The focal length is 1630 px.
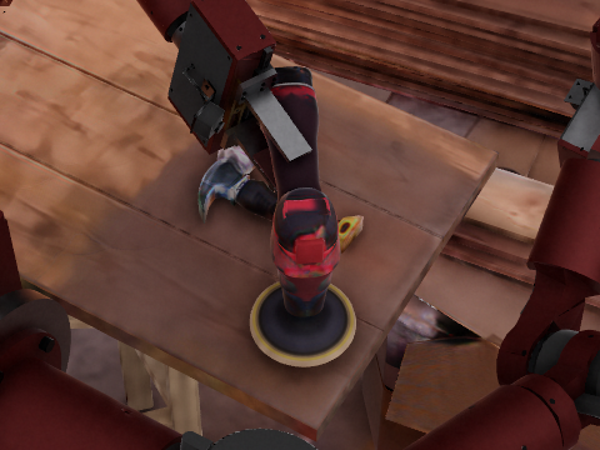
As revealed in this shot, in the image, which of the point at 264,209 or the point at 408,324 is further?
the point at 408,324

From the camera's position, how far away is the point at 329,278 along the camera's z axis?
1.442 metres

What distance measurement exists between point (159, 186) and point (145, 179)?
1.7 centimetres

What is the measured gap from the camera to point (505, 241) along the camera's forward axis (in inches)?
72.20

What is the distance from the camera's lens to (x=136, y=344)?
1549 mm

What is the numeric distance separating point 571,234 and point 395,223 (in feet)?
1.038

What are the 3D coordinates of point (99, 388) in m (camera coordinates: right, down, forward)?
(-0.290, 0.236, 2.362)

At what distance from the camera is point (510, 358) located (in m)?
1.323

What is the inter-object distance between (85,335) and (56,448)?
1.404m

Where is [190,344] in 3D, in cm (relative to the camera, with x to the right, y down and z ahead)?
(-10.3, 11.2, 153.4)

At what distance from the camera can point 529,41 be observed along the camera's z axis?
6.105 ft

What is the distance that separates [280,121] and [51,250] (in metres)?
0.295

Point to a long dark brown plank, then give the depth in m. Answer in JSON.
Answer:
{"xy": [449, 73], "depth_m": 1.909}

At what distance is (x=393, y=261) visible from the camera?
5.229ft

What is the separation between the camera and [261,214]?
1611 mm

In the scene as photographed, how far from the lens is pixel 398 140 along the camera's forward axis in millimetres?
1684

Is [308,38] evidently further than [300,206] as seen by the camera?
Yes

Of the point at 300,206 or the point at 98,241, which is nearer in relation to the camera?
the point at 300,206
